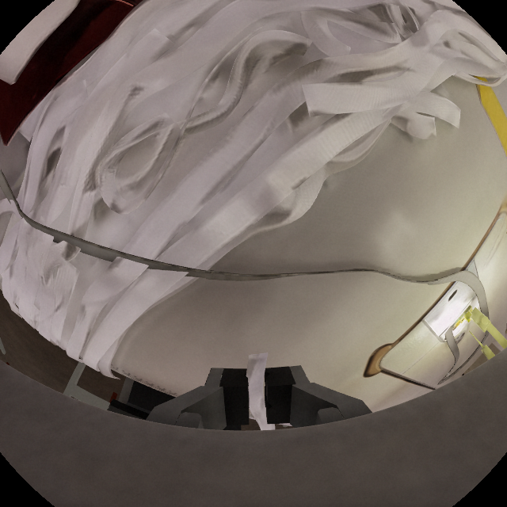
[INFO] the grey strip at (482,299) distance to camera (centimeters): 13.6
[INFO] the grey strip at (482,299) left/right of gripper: right
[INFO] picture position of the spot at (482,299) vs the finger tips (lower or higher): higher
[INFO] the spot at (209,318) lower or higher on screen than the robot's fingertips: higher
